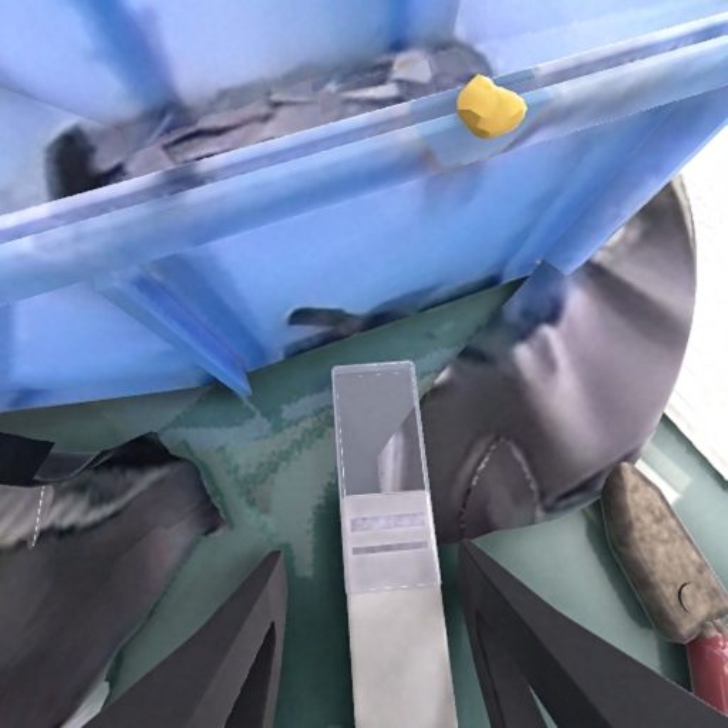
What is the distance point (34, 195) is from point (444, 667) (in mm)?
156

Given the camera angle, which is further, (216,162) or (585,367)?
(585,367)

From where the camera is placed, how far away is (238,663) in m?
0.06

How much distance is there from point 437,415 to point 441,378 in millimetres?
11

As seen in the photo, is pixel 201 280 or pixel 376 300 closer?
pixel 201 280

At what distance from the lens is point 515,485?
4.01 inches

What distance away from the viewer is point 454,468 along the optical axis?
104 mm

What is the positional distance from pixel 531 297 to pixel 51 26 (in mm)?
153

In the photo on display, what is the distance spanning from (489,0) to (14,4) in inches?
5.27

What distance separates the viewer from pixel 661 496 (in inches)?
3.94

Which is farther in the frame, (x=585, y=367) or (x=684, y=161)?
(x=585, y=367)

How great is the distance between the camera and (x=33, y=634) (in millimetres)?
87

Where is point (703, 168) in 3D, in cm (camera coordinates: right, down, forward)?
(11.6, -6.7, 13.6)

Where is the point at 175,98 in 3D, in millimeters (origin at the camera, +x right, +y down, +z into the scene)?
(-64, -90, 135)

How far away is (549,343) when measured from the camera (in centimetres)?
10.9

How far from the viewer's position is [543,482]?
10.2 centimetres

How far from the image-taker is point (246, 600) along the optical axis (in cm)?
7.2
